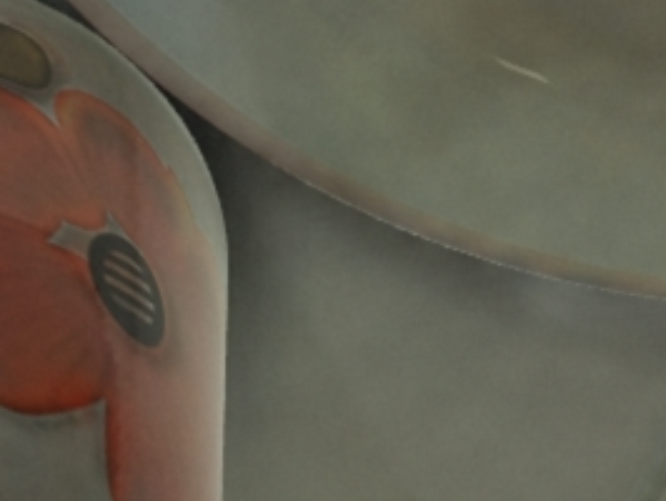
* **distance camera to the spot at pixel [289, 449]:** 25.6 centimeters.
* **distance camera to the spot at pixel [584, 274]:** 20.5 centimeters.
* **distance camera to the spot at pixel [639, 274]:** 20.6 centimeters.
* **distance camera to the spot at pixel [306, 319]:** 24.5 centimeters.
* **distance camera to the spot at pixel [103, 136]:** 20.2 centimeters.
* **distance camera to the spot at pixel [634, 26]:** 21.4 centimeters.
